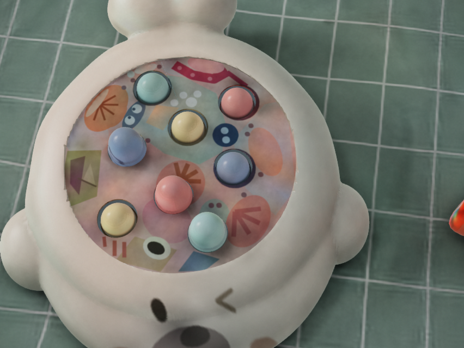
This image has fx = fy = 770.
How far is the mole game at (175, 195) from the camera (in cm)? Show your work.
True size ≈ 20.7 cm
Opposite edges: (68, 330), (280, 65)
Apparent size = sqrt((280 - 68)^2 + (330 - 65)^2) = 339 px
Depth = focal length * true size / apparent size = 770 * 20.7 / 339 = 47.0 cm
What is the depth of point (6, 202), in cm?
50.7
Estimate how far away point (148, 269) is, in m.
0.44
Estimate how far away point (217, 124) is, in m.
0.48
